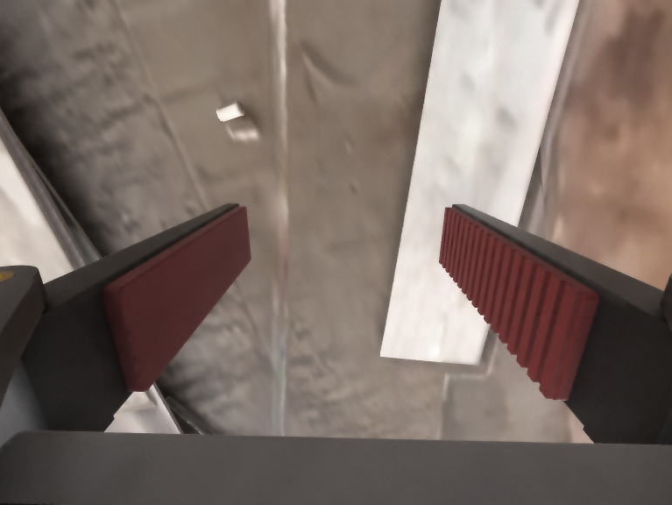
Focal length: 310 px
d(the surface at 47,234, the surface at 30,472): 16.4 cm
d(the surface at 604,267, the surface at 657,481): 4.6 cm
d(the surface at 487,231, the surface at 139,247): 8.3 cm
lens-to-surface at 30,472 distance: 2.1 cm
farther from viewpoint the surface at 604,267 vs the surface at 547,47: The surface at 547,47
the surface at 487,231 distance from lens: 8.2 cm
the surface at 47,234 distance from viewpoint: 14.1 cm
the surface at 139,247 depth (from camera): 6.7 cm
